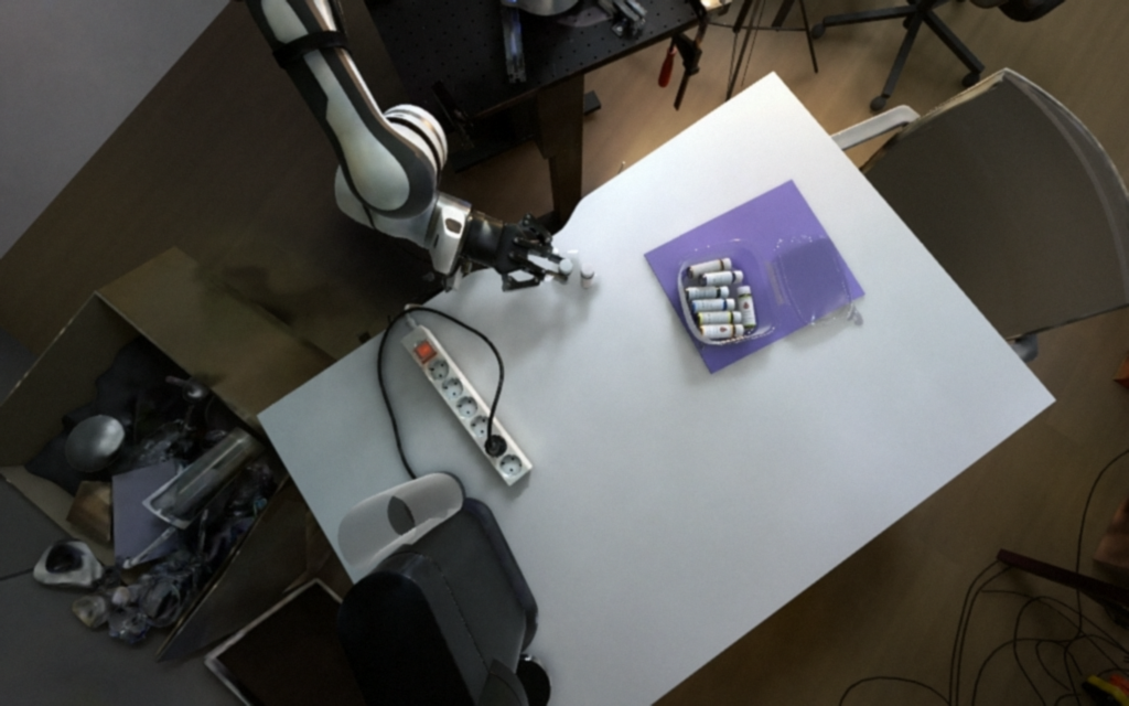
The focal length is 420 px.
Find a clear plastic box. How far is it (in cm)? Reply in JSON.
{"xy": [827, 303], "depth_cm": 76.3}
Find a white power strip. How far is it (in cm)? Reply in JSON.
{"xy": [460, 391], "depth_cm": 75.9}
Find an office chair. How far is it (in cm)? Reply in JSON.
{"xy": [914, 18], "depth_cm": 154.4}
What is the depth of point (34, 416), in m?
1.103
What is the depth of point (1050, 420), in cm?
146.7
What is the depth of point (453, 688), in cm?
44.5
